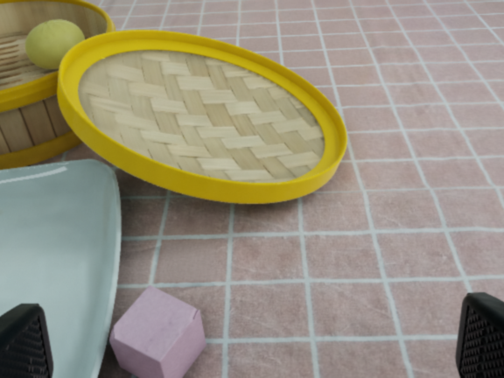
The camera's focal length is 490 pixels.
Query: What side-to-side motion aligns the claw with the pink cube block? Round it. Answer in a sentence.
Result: The side offset from the fingertips to the pink cube block works out to 4 cm left.
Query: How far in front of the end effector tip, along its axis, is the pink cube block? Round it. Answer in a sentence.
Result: In the pointing direction, the distance still to close between the jaws and the pink cube block is 9 cm.
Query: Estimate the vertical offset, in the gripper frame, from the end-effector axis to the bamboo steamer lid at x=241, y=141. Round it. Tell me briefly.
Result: The gripper should go 2 cm down.
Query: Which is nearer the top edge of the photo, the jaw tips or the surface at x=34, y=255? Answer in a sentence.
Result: The surface at x=34, y=255 is closer to the top edge than the jaw tips.
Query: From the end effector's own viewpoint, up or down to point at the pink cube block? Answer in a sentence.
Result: To aim directly at the pink cube block, the end effector must shift, in its own camera frame, down.
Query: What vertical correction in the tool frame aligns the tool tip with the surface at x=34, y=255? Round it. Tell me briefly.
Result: Move 7 cm down.
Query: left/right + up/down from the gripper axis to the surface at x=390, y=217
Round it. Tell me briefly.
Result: Move the gripper 10 cm right and 6 cm down.
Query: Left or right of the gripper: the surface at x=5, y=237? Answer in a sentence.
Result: For alignment with the surface at x=5, y=237, the direction of travel is left.
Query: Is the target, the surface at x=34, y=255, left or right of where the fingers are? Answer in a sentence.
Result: For alignment with the surface at x=34, y=255, the direction of travel is left.
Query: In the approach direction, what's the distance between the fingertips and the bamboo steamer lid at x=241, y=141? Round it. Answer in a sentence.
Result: In the pointing direction, the distance still to close between the jaws and the bamboo steamer lid is 27 cm.
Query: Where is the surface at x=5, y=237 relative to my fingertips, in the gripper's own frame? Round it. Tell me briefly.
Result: Go 16 cm left, 7 cm down and 20 cm forward.
